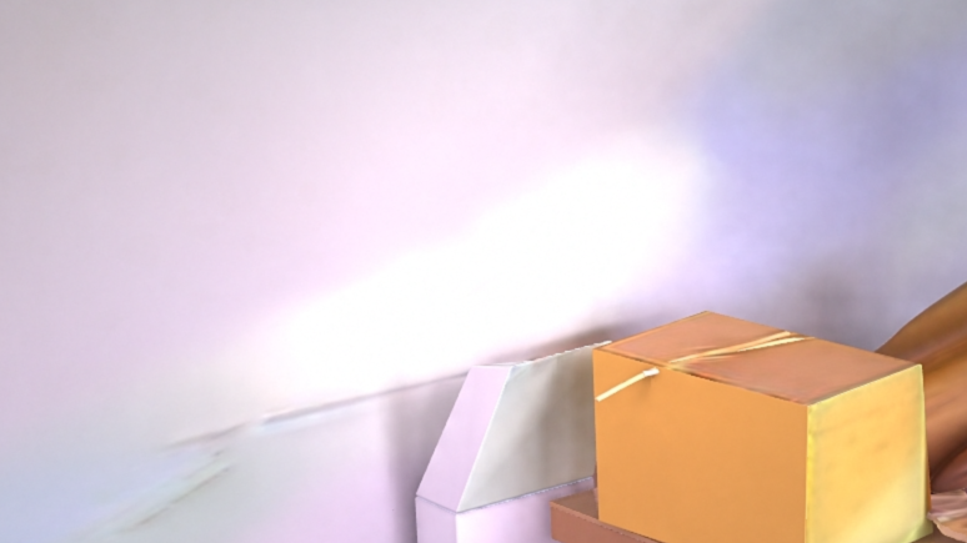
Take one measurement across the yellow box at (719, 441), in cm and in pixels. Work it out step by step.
True size ≈ 44.1 cm
Endpoints: (594, 410), (930, 493)
Apparent size = √((930 - 594)² + (493 - 410)²) = 346 px
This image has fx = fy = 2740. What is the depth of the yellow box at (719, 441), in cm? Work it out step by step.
Depth = focal length · true size / apparent size = 2740 · 44.1 / 346 = 349.2 cm
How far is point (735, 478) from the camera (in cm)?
338.8
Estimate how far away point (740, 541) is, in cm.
340.0
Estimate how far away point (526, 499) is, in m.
3.690
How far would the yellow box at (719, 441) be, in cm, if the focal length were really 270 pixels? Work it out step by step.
Depth = focal length · true size / apparent size = 270 · 44.1 / 346 = 34.4 cm
